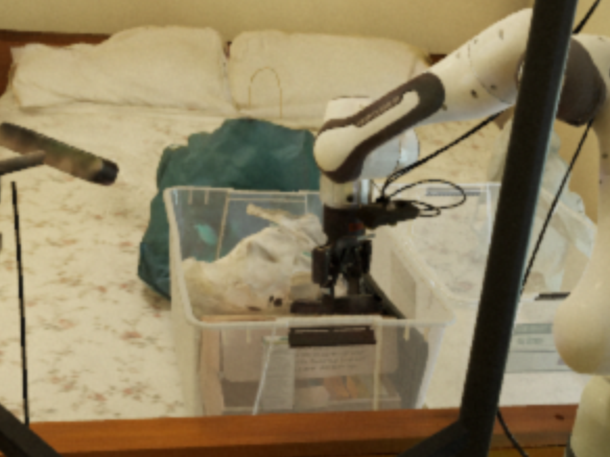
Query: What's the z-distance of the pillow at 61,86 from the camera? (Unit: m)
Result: Around 2.82 metres.
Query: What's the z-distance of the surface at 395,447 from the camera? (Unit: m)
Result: Around 1.36 metres.
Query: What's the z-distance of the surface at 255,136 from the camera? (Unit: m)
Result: Around 1.83 metres.
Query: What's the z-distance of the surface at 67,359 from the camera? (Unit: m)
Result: Around 1.65 metres.
